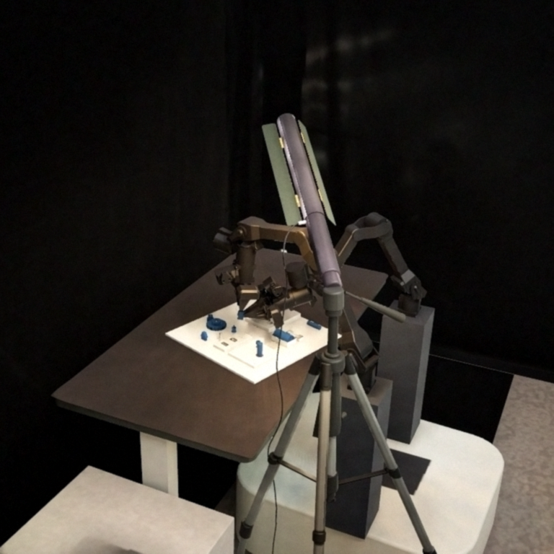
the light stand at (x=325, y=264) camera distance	1.6 meters
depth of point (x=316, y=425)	1.7 meters
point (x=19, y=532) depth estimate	1.9 meters
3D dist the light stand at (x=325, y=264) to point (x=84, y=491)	1.0 meters
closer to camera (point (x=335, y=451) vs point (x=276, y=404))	point (x=335, y=451)
